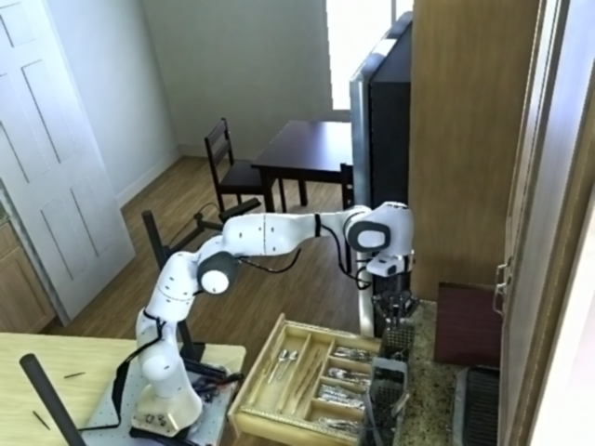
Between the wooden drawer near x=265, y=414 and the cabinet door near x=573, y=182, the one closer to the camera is the cabinet door.
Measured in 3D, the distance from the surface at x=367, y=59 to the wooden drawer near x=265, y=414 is 3.9 feet.
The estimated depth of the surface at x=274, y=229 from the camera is 4.1 feet.
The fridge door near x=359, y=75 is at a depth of 4.7 feet.
